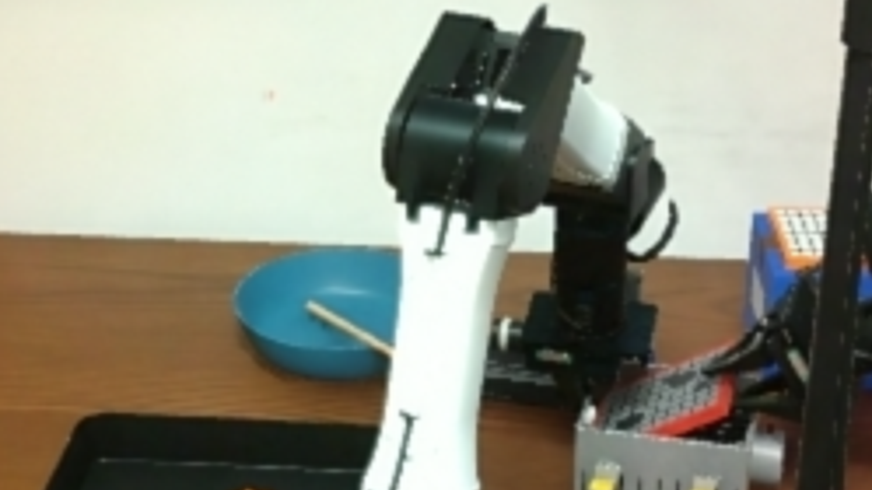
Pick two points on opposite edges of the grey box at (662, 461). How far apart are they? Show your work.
Physical size ≈ 16.5 cm
Edges: (574, 456), (780, 470)
Size in pixels = √((780 − 574)² + (470 − 456)²) = 206 px
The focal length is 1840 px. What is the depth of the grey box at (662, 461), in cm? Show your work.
Distance = focal length × physical size ÷ size in pixels = 1840 × 16.5 ÷ 206 = 147.4 cm
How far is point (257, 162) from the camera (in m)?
1.89
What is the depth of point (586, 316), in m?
1.42
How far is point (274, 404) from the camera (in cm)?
163.6
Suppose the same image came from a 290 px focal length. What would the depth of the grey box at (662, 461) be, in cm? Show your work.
Distance = focal length × physical size ÷ size in pixels = 290 × 16.5 ÷ 206 = 23.2 cm
